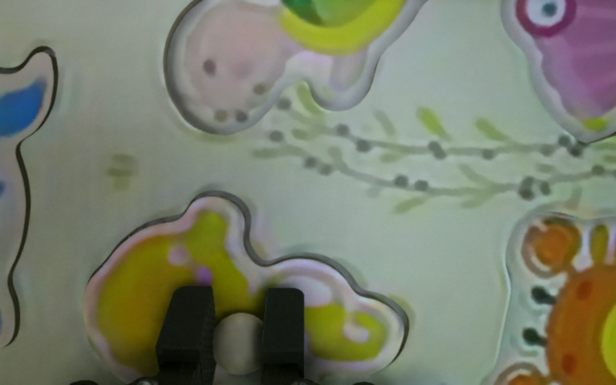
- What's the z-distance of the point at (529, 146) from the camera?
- 4.9 in
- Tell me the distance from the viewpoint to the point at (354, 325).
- 4.9 in
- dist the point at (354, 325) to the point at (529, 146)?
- 2.2 in
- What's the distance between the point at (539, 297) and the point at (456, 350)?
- 0.9 in
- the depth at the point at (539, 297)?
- 5.1 in
